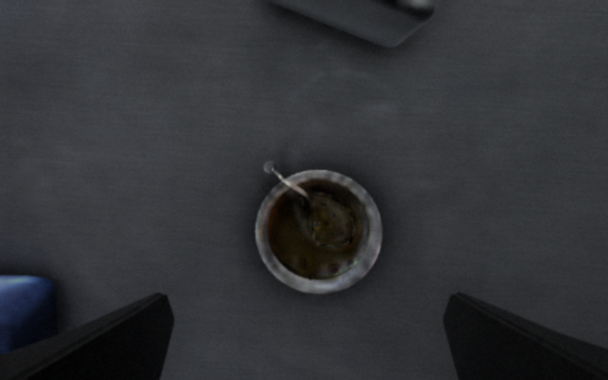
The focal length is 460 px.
<question>Taking 0.18 m as the threshold, is the surface at (503, 374) beyond it from the camera?</question>
<answer>no</answer>
<question>depth of the surface at (387, 78)</question>
<answer>about 0.164 m</answer>
<question>What's the z-distance of the surface at (142, 320) from the camera?</question>
<answer>about 0.095 m</answer>
<question>If I drew a straight line from the surface at (60, 89) to the surface at (387, 78), how long would it be?</question>
<answer>about 0.119 m</answer>
<question>depth of the surface at (240, 35)</question>
<answer>about 0.163 m</answer>
<question>Say the depth of the surface at (75, 64).</question>
<answer>about 0.165 m</answer>
<question>Work out how far the surface at (503, 374) is from the surface at (75, 64).</question>
<answer>about 0.165 m</answer>
